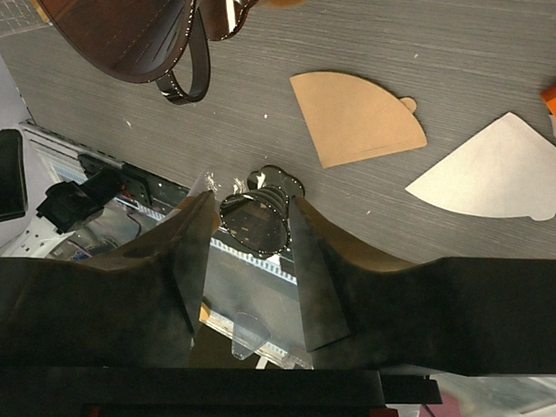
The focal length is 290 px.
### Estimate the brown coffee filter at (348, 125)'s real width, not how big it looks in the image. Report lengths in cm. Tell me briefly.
Best guess: 11.1 centimeters.

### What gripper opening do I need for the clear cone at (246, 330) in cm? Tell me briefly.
roughly 9.9 centimeters

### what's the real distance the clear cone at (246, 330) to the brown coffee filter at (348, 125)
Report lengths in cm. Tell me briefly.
Estimated: 60.1 centimeters.

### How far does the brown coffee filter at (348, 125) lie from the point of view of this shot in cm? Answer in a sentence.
That's 32.2 centimeters.

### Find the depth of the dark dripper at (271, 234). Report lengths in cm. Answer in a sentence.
I'd estimate 41.5 centimeters.

